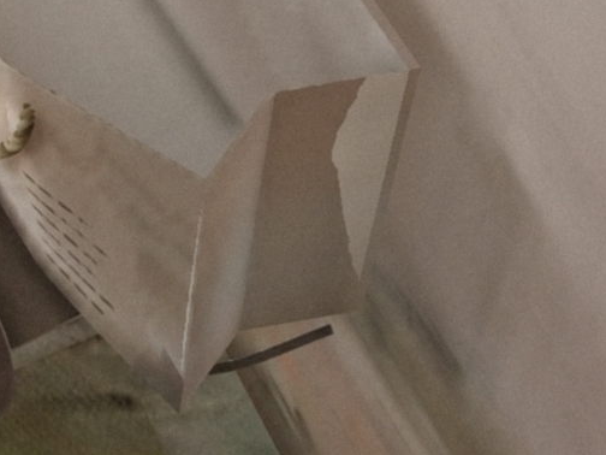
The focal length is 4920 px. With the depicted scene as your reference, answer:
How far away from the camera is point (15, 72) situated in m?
1.599

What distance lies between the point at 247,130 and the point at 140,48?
216 mm

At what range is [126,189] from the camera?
1.633 metres

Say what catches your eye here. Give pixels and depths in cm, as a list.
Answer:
- white paper bag (138, 177): 161.8 cm

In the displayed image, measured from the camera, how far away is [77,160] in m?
1.637

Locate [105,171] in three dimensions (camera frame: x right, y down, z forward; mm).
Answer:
(-66, -19, 1630)

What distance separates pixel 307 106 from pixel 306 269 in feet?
0.462

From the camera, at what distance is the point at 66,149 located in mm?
1634

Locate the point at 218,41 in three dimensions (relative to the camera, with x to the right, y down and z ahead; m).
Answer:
(-0.031, -0.067, 1.770)

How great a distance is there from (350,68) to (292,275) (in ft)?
0.387

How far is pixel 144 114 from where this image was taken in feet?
5.899

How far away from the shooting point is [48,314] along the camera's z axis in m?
1.787

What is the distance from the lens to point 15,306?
5.862 ft

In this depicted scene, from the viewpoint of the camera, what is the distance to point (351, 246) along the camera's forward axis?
1.738 meters
